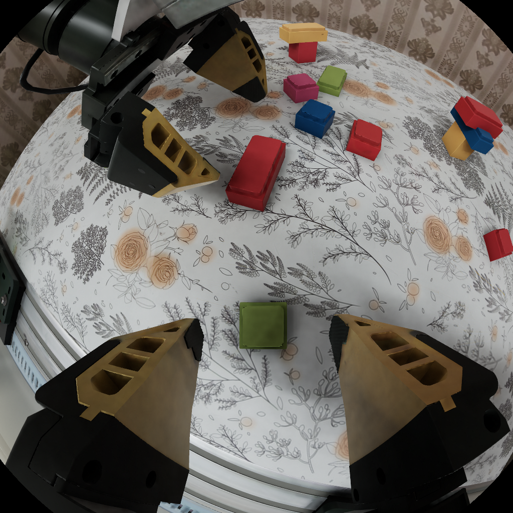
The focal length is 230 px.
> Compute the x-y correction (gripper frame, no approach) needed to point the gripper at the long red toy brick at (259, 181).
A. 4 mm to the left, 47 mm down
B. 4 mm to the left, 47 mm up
B
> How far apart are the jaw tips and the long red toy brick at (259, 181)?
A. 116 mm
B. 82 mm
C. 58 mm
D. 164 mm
A
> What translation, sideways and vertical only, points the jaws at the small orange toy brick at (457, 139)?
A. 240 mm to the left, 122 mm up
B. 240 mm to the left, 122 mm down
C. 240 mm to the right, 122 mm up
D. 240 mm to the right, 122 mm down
C
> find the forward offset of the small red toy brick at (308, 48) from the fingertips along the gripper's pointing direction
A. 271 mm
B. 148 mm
A
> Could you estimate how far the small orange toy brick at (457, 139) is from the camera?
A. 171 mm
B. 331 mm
A
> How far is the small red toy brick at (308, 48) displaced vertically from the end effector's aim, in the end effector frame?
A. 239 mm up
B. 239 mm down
A
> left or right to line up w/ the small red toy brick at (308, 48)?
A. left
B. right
B
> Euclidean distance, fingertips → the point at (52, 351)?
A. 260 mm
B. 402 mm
A
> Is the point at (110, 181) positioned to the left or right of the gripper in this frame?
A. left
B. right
A
